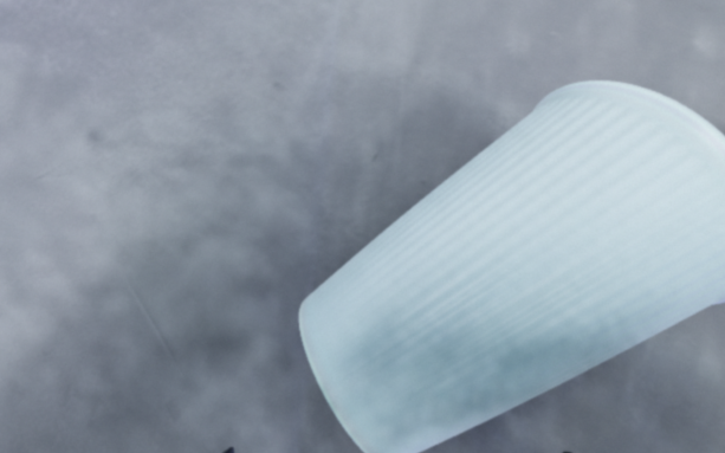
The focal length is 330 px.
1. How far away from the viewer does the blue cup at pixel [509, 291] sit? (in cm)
Maybe 7.0 centimetres.
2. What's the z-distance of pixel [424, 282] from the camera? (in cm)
7.7 centimetres.
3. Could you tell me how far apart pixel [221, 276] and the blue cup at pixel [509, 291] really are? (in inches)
Around 4.9 inches, point to point.
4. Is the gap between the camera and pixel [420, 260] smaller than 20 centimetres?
yes
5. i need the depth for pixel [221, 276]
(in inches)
Estimated at 5.9 inches.
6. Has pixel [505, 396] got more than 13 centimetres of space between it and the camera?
no
